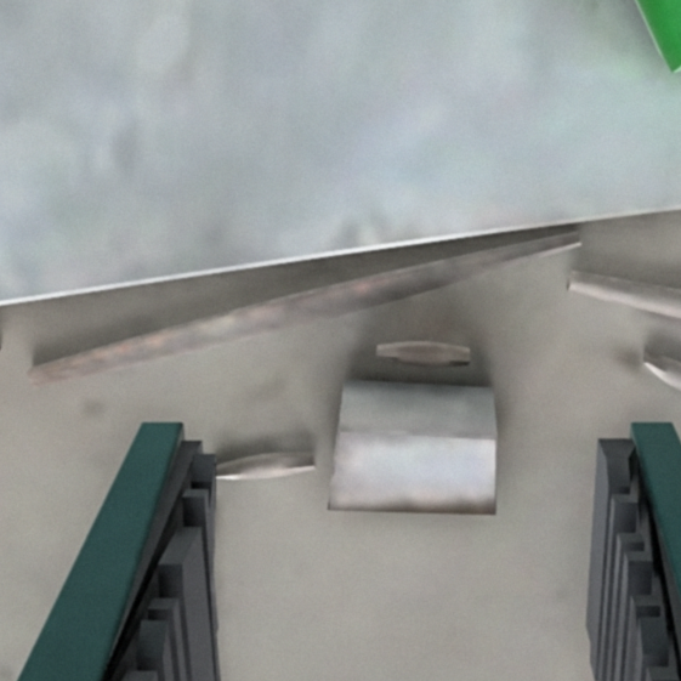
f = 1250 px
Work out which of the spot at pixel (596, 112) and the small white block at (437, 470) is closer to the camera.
The spot at pixel (596, 112) is closer to the camera.

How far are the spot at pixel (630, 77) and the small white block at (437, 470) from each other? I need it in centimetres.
About 4.7 cm.

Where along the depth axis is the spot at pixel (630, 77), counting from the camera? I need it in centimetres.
That's 10.9 cm.

